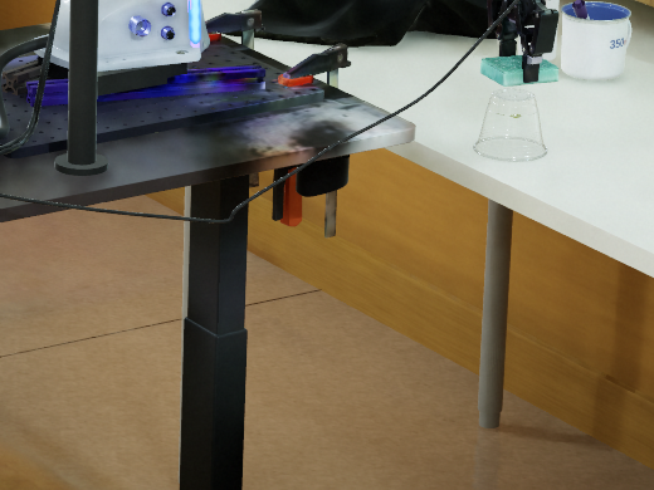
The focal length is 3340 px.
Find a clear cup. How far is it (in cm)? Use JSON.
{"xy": [518, 111], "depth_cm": 421.2}
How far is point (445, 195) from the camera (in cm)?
563.6
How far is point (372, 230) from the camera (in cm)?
583.1
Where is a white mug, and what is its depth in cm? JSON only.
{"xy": [596, 59], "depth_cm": 455.2}
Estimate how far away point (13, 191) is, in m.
3.795
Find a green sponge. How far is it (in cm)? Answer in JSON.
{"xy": [497, 65], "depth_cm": 420.9}
